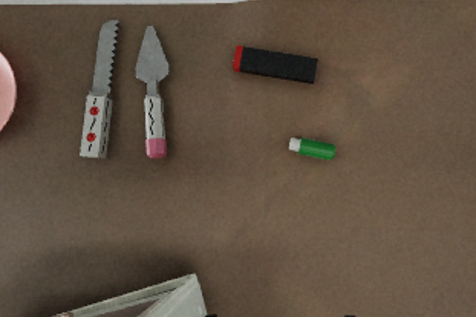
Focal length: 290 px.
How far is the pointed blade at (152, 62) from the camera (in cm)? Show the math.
Real span ≈ 5.2 cm
Edges: (136, 62), (166, 62)
Span in pixels = 166 - 136 = 30 px
Depth = focal length * real span / span in pixels = 290 * 5.2 / 30 = 50.3 cm
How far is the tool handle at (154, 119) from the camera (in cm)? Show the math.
Real span ≈ 6.8 cm
Edges: (153, 96), (155, 137)
Span in pixels = sqrt((155 - 153)^2 + (137 - 96)^2) = 41 px
Depth = focal length * real span / span in pixels = 290 * 6.8 / 41 = 48.1 cm
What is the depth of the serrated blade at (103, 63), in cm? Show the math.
Real span ≈ 13.6 cm
Edges: (100, 96), (107, 21)
Span in pixels = sqrt((107 - 100)^2 + (96 - 21)^2) = 75 px
Depth = focal length * real span / span in pixels = 290 * 13.6 / 75 = 52.6 cm
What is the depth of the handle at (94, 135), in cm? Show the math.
Real span ≈ 10.2 cm
Edges: (92, 157), (100, 96)
Span in pixels = sqrt((100 - 92)^2 + (157 - 96)^2) = 62 px
Depth = focal length * real span / span in pixels = 290 * 10.2 / 62 = 47.7 cm
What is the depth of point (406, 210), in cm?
47.9
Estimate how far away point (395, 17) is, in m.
0.50
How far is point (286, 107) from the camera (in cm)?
49.0
